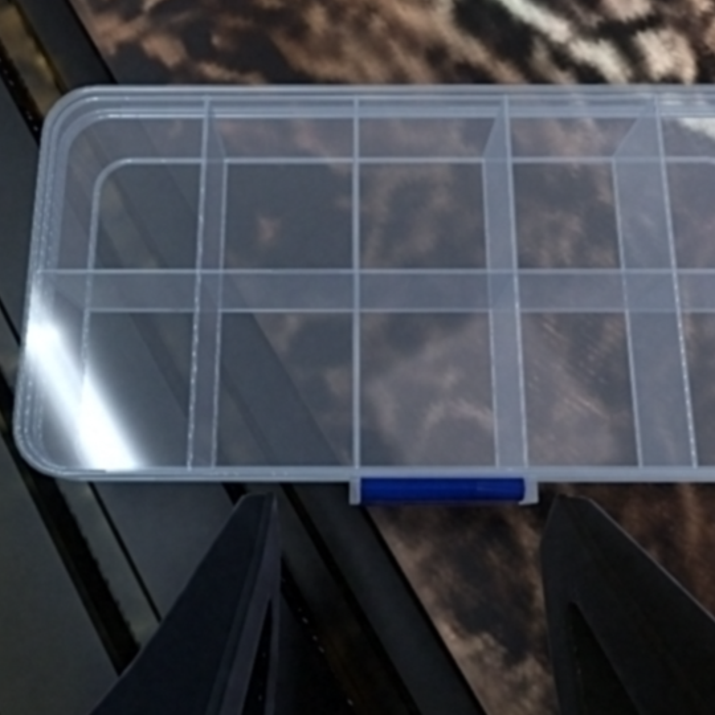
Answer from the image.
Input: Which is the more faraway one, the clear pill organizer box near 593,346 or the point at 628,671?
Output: clear pill organizer box near 593,346
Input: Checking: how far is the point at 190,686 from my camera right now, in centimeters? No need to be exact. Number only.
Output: 7
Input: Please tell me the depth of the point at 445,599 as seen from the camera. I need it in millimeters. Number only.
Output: 124
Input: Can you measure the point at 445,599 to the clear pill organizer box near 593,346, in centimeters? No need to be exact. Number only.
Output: 5
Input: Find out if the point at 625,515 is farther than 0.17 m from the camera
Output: No.
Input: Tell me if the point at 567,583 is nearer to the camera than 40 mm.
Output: No.
